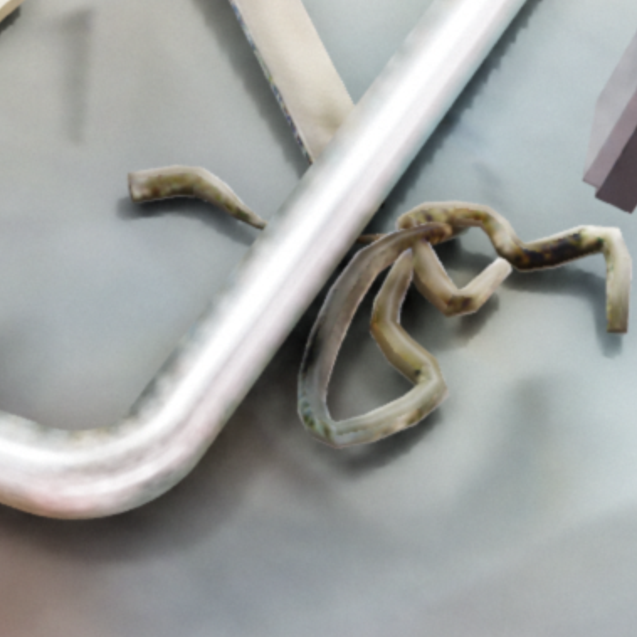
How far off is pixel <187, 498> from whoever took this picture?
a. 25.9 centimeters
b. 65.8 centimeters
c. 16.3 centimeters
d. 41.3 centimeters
d.
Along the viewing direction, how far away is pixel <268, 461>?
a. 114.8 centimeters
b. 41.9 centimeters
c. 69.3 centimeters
b.
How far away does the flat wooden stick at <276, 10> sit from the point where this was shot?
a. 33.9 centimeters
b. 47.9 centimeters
b.
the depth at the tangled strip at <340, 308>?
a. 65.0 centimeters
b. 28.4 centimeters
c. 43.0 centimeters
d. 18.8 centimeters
c.
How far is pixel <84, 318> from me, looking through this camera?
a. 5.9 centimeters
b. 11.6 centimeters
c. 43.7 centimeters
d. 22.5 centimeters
c.
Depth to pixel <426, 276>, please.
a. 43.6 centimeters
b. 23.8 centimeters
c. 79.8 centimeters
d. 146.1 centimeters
a.
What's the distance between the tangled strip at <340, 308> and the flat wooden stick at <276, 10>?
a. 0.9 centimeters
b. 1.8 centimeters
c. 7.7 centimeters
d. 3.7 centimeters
c.
